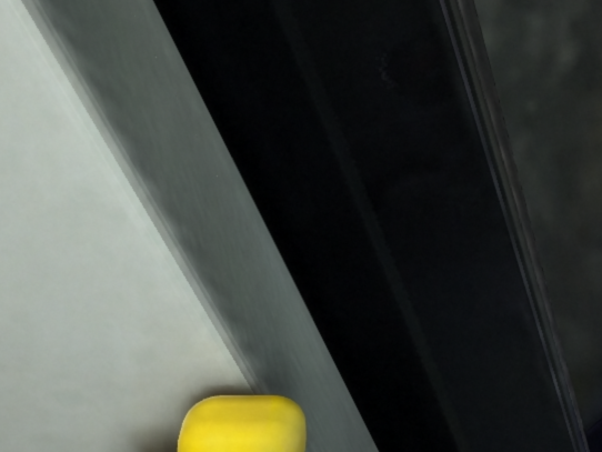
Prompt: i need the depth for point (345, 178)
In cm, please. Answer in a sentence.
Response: Point (345, 178) sits about 19.0 cm away.

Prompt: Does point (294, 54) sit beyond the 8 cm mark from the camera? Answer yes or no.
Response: Yes

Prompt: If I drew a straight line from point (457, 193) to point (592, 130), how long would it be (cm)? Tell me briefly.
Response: ~110.3 cm

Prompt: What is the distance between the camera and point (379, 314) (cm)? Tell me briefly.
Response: Roughly 21.3 cm.

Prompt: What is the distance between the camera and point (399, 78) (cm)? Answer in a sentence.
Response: Point (399, 78) sits about 17.6 cm away.

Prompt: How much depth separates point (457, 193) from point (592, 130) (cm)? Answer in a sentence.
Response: My estimate is 106.2 cm.

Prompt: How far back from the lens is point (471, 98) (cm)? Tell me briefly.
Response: Maybe 18.0 cm.

